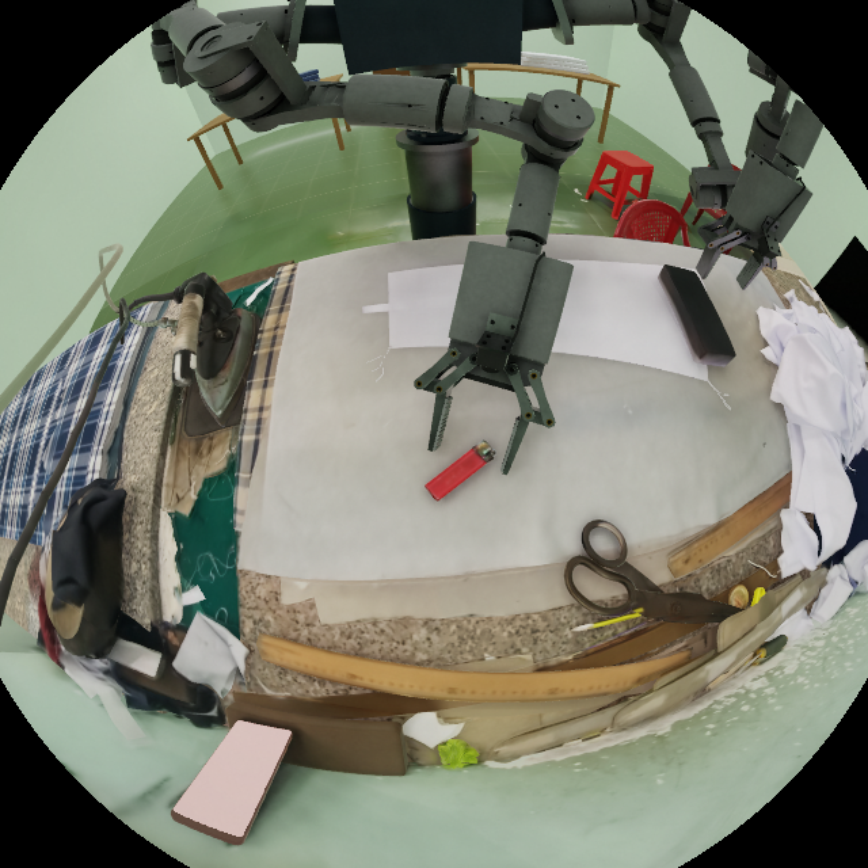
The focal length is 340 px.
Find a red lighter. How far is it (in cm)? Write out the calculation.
Pixel: (484, 457)
Endpoints: (430, 494), (490, 447)
Size in pixels = sqrt((490 - 430)^2 + (494 - 447)^2) = 76 px
Real size ≈ 8.1 cm
Distance = focal length * real size / size in pixels = 340 * 8.1 / 76 = 36.2 cm
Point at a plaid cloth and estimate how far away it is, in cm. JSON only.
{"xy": [247, 448], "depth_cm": 39.5}
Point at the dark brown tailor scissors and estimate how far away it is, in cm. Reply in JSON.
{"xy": [672, 602], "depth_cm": 27.5}
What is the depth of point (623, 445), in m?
0.360
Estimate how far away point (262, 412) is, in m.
0.412
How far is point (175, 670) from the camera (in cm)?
28.8
